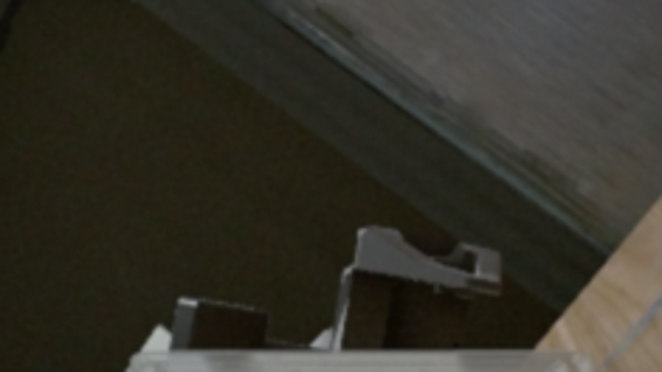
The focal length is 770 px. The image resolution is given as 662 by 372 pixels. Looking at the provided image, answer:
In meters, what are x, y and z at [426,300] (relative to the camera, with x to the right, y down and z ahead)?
(0.048, 0.058, 0.382)

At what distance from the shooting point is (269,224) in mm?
2047

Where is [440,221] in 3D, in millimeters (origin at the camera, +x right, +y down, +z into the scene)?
(272, 91, 1918)

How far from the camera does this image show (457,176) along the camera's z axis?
1.91 m

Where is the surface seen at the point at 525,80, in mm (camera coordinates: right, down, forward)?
(496, -265, 2009)

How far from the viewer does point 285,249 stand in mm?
2048

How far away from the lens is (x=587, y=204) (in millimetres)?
1989

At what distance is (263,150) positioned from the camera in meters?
2.08

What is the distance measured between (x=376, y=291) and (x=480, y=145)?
5.604ft

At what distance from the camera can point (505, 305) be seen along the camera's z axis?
1974mm

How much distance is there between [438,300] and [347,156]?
157.7cm

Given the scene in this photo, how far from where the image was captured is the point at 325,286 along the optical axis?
6.686ft

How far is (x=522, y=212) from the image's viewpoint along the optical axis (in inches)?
74.29

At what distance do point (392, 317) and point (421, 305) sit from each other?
0.02m

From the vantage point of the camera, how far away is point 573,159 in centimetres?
199.3

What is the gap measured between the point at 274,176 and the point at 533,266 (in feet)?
2.32
